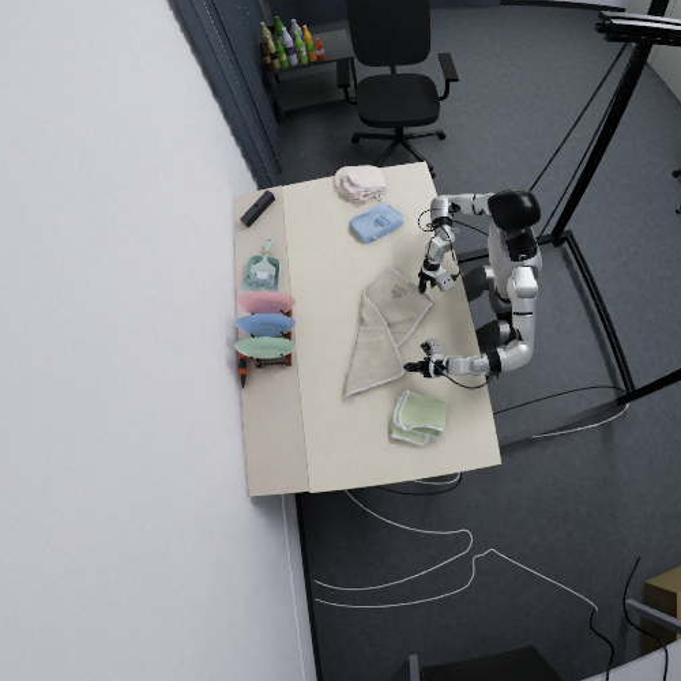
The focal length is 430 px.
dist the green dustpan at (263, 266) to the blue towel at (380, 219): 47 cm.
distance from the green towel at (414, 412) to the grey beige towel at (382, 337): 27 cm.
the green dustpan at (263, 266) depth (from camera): 153 cm.
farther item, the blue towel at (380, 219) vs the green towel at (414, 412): The blue towel.
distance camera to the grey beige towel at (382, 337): 141 cm.
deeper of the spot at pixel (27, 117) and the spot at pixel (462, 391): The spot at pixel (462, 391).
